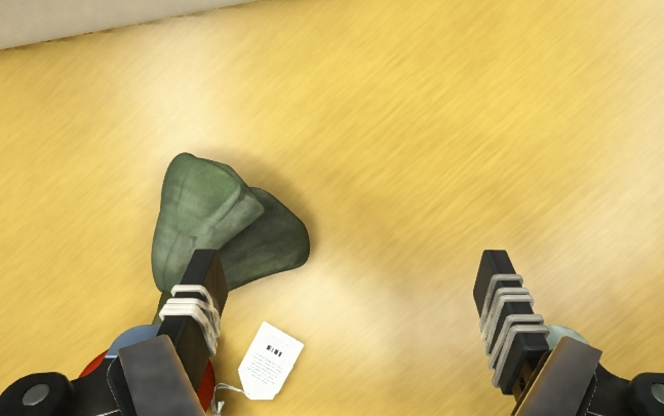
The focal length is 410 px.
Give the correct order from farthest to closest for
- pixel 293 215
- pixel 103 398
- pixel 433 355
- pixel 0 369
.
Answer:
pixel 0 369
pixel 433 355
pixel 293 215
pixel 103 398

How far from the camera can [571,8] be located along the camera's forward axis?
266 millimetres

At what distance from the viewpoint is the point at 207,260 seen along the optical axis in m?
0.126

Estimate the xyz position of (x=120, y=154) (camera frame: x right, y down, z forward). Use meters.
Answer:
(-0.145, -0.036, 0.288)

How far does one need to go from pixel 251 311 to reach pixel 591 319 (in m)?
0.232

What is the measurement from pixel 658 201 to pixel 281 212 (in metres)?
0.249

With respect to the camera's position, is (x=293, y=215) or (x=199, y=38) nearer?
(x=293, y=215)

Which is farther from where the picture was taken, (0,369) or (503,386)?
(0,369)

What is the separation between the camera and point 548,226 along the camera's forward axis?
0.269 meters

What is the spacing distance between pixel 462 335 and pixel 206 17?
0.907 feet

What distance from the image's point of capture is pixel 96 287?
29.0 cm

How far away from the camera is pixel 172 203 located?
9.40 inches

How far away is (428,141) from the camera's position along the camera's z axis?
274 mm

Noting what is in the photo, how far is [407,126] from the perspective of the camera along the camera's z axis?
27.4cm

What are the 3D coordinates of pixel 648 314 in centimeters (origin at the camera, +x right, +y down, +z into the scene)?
(21.4, 7.2, 26.6)

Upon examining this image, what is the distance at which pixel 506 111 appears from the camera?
27.0cm

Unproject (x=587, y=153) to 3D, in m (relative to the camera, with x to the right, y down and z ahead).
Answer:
(0.171, -0.036, 0.267)

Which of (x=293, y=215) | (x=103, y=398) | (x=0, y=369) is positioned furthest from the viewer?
(x=0, y=369)

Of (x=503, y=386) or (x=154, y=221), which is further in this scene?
(x=154, y=221)

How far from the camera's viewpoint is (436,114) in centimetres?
27.3

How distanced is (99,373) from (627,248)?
0.305 meters

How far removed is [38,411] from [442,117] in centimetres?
25.2

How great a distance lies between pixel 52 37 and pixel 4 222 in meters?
0.131
